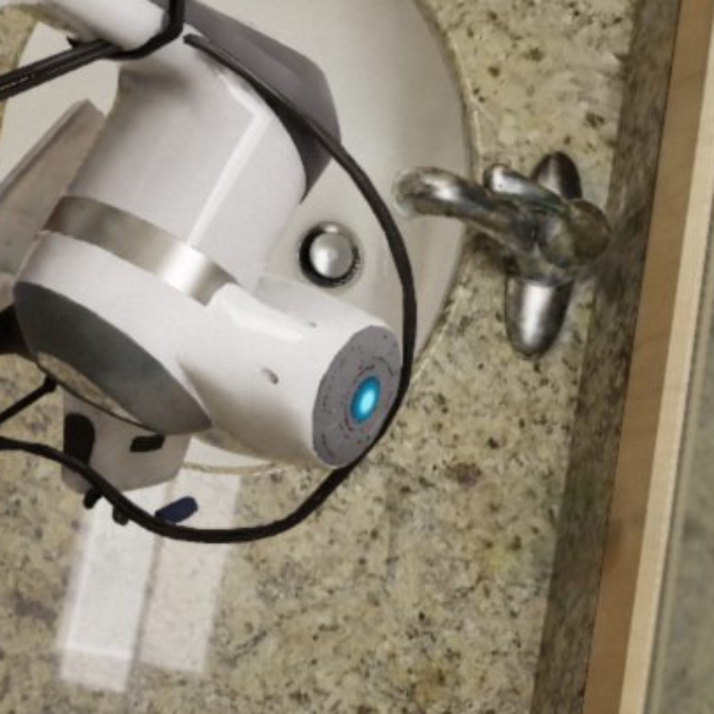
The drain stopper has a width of 0.04 metres.
